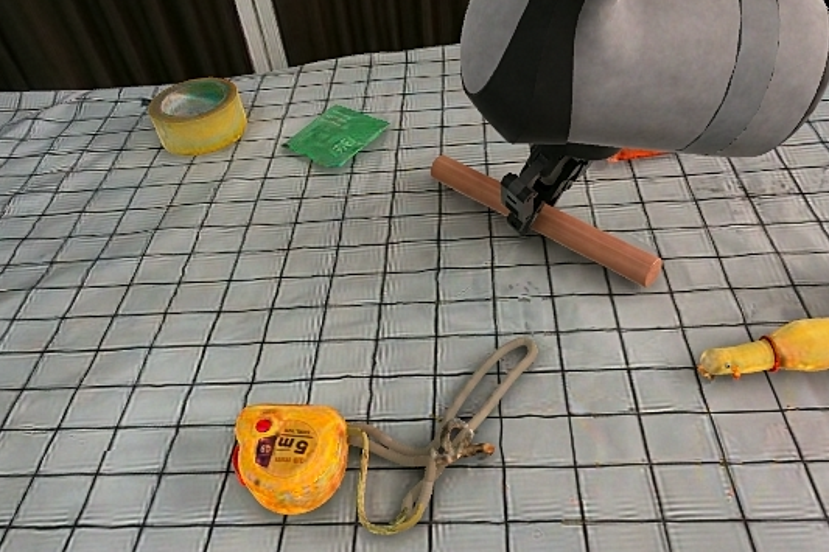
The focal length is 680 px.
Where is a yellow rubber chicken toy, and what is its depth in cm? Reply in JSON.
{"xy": [800, 341], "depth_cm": 46.8}
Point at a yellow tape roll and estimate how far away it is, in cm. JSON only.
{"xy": [198, 126], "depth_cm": 75.2}
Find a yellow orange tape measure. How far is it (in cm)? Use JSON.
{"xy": [307, 439], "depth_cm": 44.0}
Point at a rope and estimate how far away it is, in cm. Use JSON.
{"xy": [450, 453], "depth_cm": 44.4}
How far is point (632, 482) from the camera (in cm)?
43.4
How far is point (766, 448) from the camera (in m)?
0.44
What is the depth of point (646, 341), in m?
0.52
